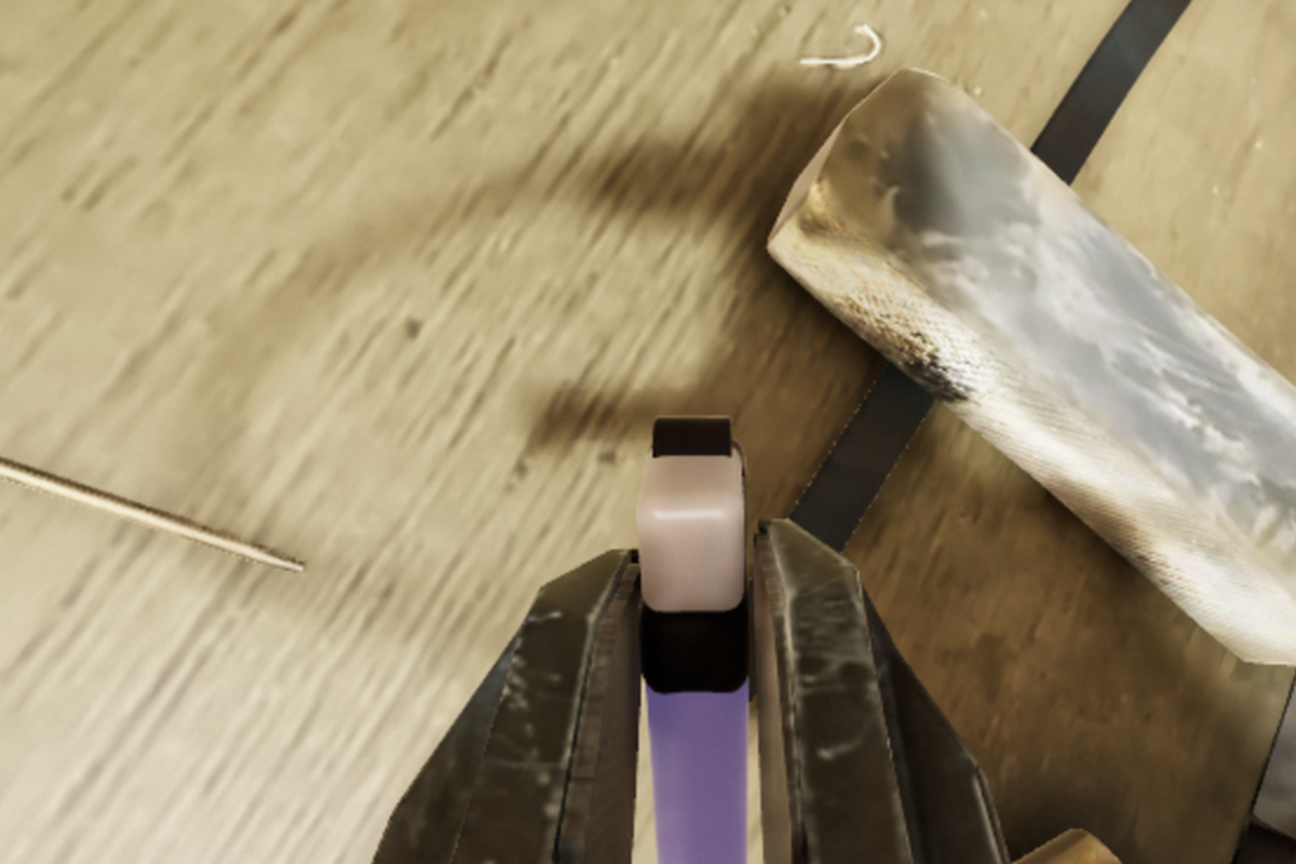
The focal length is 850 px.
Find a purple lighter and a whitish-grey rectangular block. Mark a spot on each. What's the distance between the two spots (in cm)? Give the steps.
Purple lighter: pixel (705, 825), depth ~ 9.5 cm
Whitish-grey rectangular block: pixel (1172, 428), depth ~ 20.2 cm
Gap in the image plane ~ 12.0 cm
Depth gap = 20.2 - 9.5 = 10.7 cm
Distance = sqrt(gap in the image plane**2 + depth gap**2) = sqrt(12.0**2 + 10.7**2) = 16.1 cm
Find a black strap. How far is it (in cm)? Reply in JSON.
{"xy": [1109, 73], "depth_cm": 25.9}
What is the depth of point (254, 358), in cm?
18.4
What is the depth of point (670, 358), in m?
0.211
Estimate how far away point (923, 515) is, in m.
0.224
